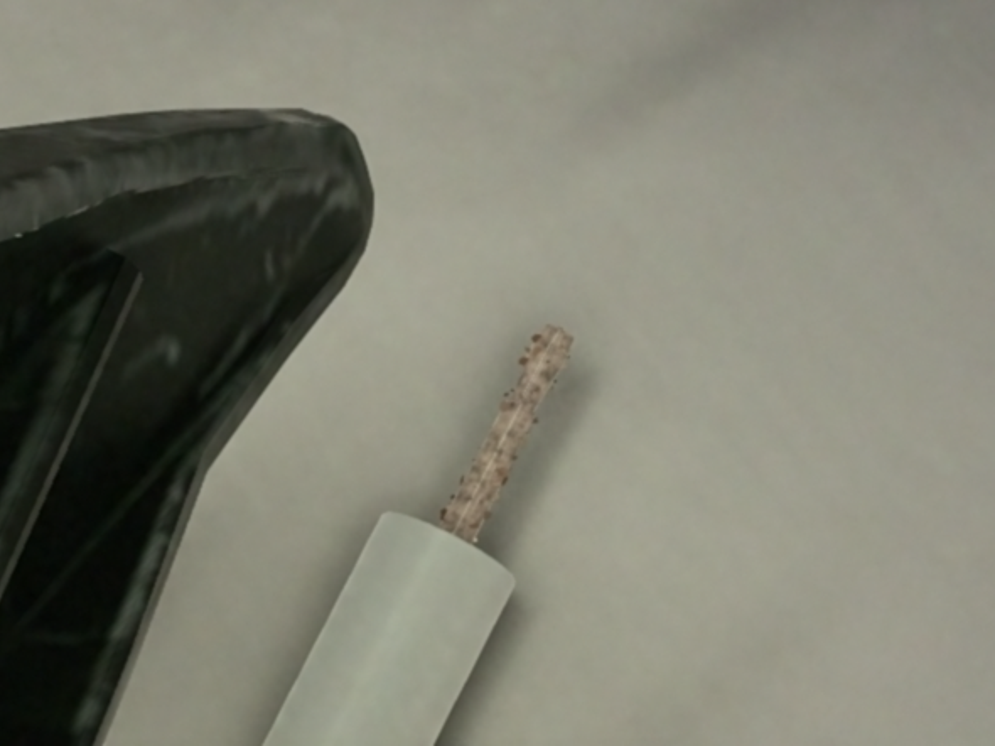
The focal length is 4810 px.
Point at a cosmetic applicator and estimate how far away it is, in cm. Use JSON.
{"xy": [395, 628], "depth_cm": 46.3}
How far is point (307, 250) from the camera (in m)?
0.38
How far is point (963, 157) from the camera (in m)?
0.48
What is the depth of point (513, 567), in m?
0.48
